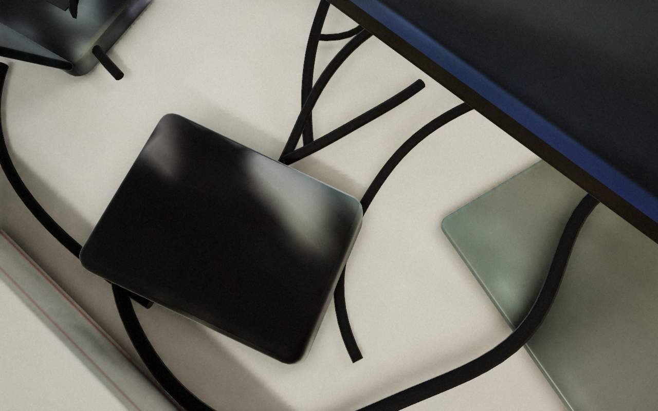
How wide is the flat black box at column 265, row 276 from the gripper's point of view, in centimetres? Roughly is fine.
11 centimetres
How much distance separates the camera from the flat black box at column 265, row 276, in centimetres? Roughly is fine.
22 centimetres
